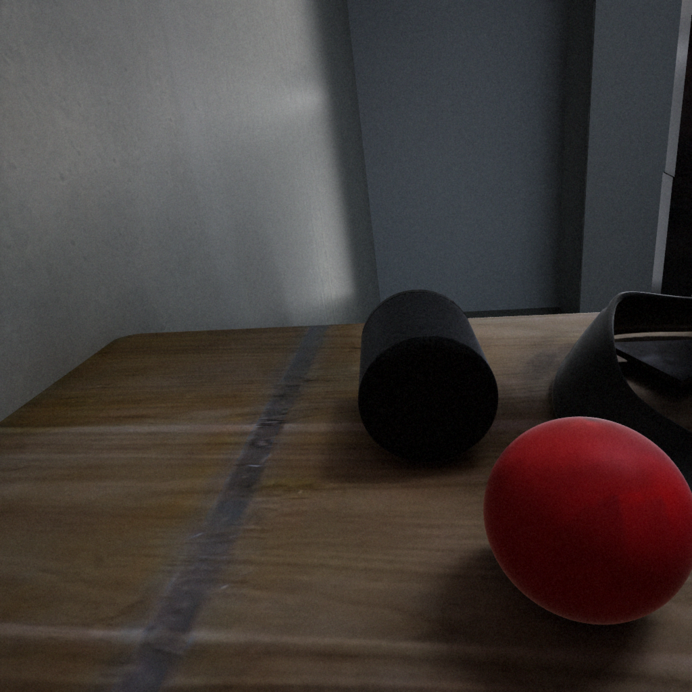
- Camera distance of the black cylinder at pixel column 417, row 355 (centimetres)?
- about 30.9 centimeters
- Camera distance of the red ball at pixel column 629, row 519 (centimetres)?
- about 18.7 centimeters
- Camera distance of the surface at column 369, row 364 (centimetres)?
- about 31.8 centimeters
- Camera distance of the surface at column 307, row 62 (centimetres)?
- about 172.4 centimeters
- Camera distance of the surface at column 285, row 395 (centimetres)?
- about 44.2 centimeters
